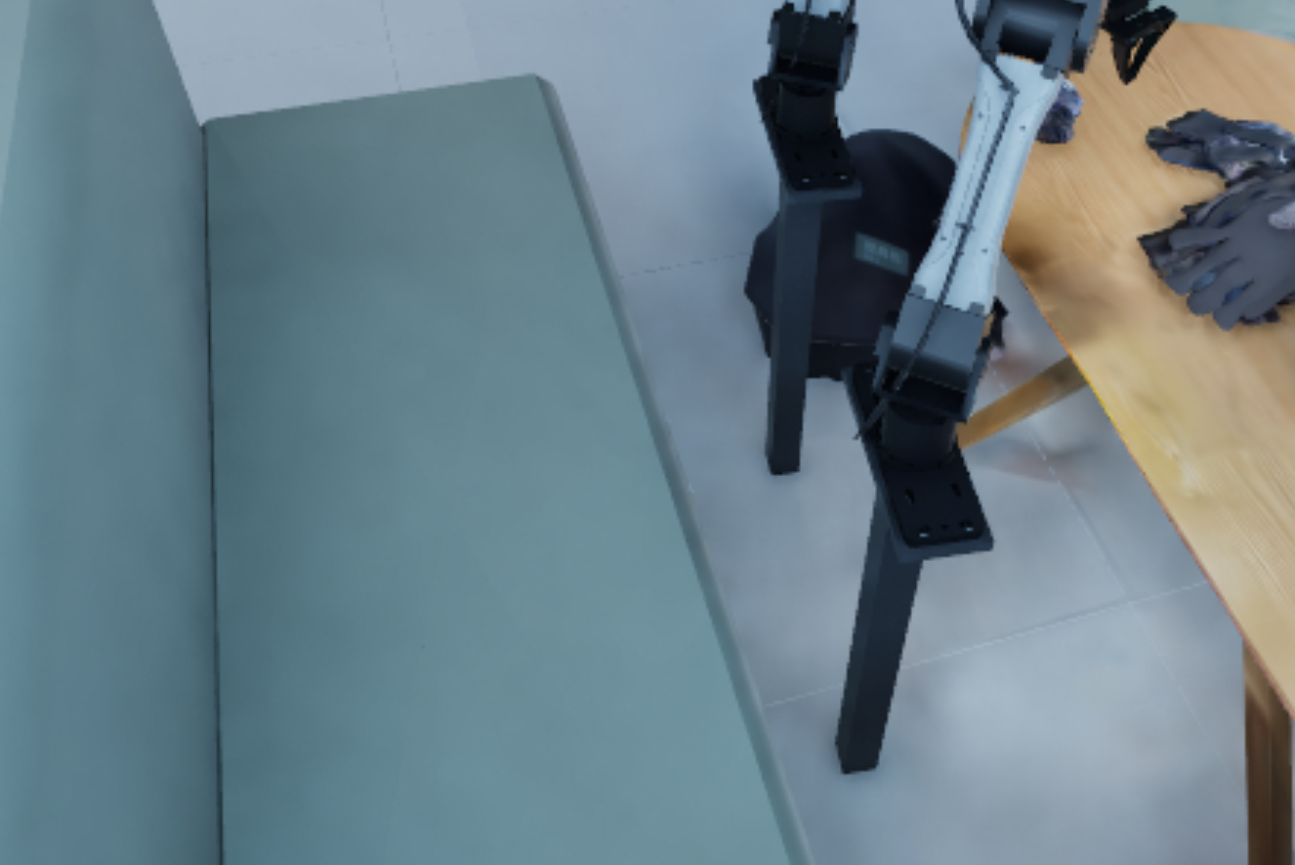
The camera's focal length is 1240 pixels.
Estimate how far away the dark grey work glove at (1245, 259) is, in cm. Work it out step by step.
Real span ≈ 9.7 cm
Endpoints: (1232, 219), (1263, 313)
Span in pixels = √((1263 − 1232)² + (313 − 219)²) = 99 px
Distance from the camera = focal length × real span ÷ span in pixels = 1240 × 9.7 ÷ 99 = 121.5 cm
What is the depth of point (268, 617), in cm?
113.8
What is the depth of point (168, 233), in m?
1.29
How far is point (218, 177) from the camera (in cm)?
154.8
